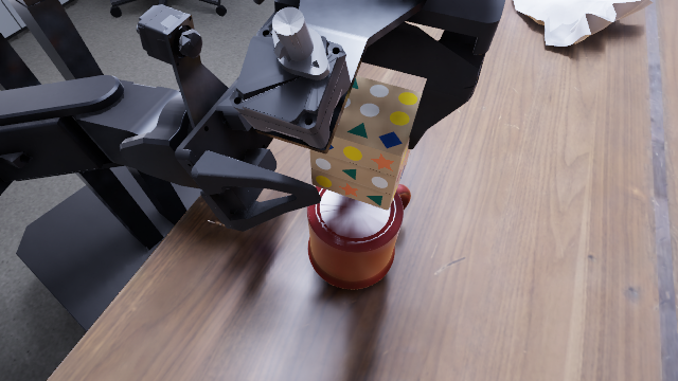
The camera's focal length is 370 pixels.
Q1. Say the depth of point (565,351).
A1. 12.9 inches

Q2. Estimate how far from the lens point (541,367) is.
A2. 12.6 inches

Q3. Which is the closer of the two, point (100,235) or point (384,126)?
A3. point (384,126)

Q4. what is distance of point (64,196) to the camera
A4. 56.8 inches

Q5. Quick one: depth of point (363,88)?
A5. 9.3 inches

Q6. How far does point (15,273) lie from the point of view of this shot?
A6. 49.7 inches

Q7. How far off is point (363,88) from point (384,126)?
A7. 1.4 inches

Q8. how far between point (15,273) and point (565,351)
A8. 62.9 inches

